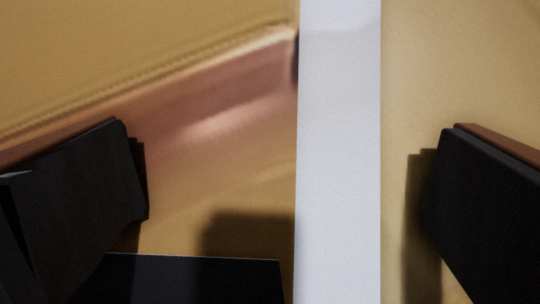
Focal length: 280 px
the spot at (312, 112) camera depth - 74 millimeters
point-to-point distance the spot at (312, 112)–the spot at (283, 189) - 22 millimeters
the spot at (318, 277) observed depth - 71 millimeters
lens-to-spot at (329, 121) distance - 73 millimeters
